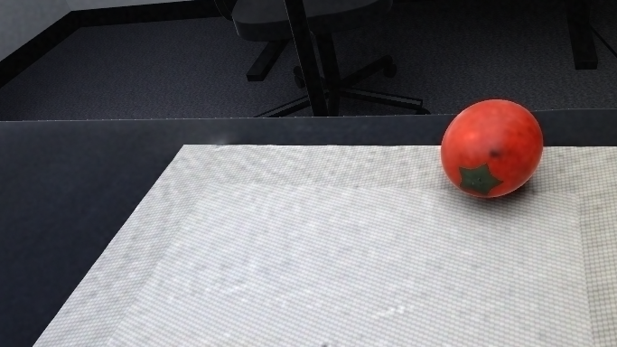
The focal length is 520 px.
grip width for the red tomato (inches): 2.1
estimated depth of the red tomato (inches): 10.3
